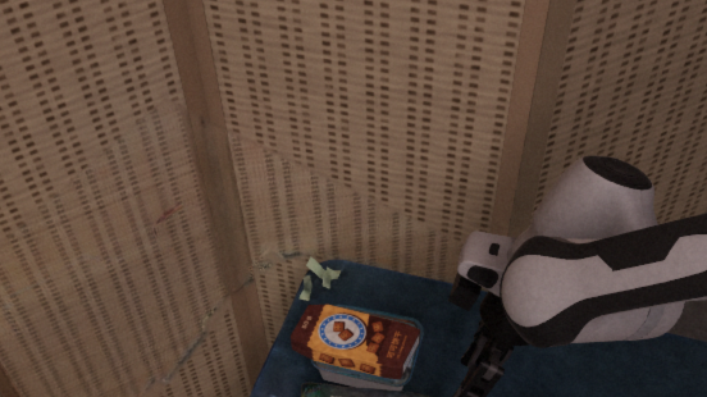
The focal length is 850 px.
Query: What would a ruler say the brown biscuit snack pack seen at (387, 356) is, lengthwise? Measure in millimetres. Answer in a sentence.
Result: Measured end to end, the brown biscuit snack pack seen at (387, 356) is approximately 165 mm.
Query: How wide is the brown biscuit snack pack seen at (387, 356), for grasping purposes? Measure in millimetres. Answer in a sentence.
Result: To fit around the brown biscuit snack pack seen at (387, 356), the fingers should spread 82 mm.
